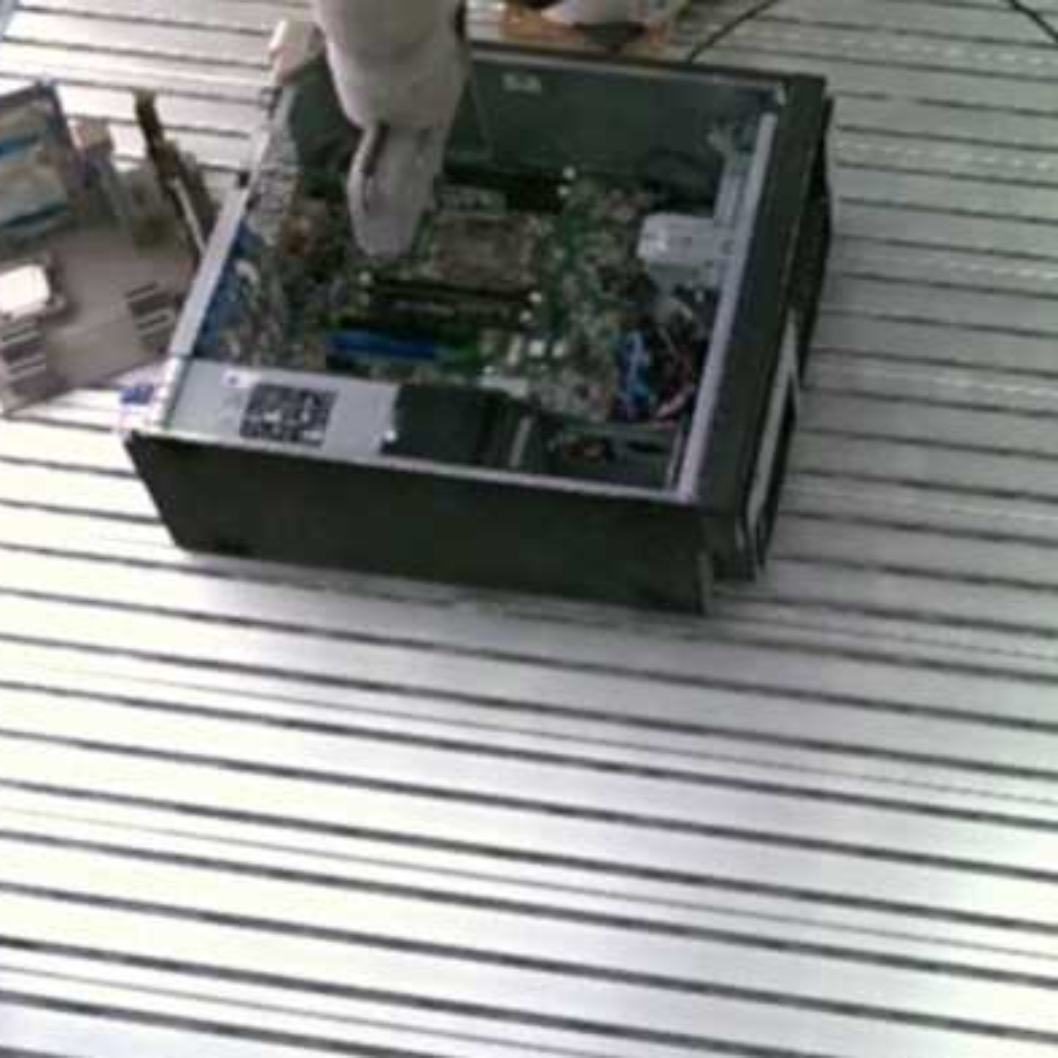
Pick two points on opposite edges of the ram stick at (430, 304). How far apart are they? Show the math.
Actual size ≈ 12.8 cm
Edge pixels: (368, 297), (519, 315)
Apparent size = √((519 − 368)² + (315 − 297)²) = 152 px
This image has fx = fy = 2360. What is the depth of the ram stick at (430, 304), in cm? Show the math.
Distance = focal length × actual size / apparent size = 2360 × 12.8 / 152 = 198.7 cm
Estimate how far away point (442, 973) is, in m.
1.690
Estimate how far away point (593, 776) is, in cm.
176.9
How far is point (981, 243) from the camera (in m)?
2.024
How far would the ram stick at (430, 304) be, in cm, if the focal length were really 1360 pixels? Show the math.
Distance = focal length × actual size / apparent size = 1360 × 12.8 / 152 = 114.5 cm
